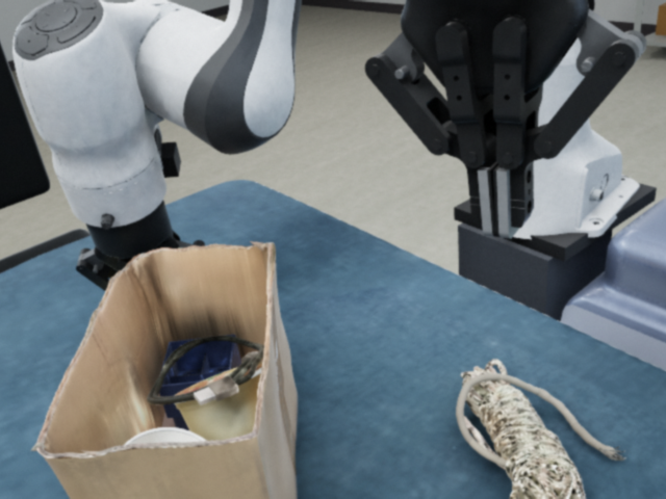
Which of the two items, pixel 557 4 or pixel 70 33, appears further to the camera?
pixel 70 33

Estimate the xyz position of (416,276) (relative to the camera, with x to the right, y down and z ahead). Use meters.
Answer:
(0.100, 0.032, 0.797)

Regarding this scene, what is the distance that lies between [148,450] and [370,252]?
20.08 inches

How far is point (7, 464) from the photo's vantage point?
60.1 cm

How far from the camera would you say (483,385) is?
0.567 metres

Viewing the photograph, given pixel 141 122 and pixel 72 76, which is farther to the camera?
pixel 141 122

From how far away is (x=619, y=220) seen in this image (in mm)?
849

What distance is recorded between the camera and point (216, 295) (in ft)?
1.995

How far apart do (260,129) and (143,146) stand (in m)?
0.108

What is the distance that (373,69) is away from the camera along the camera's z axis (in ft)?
1.073

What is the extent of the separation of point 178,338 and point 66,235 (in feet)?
3.821

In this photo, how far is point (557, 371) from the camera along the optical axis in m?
0.629

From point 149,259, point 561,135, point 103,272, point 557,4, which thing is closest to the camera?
point 557,4

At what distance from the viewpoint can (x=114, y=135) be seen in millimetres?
525

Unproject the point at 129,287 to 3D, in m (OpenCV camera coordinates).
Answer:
(-0.177, 0.033, 0.575)

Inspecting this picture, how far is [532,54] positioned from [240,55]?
10.73 inches

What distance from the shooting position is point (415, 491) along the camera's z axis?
0.529m
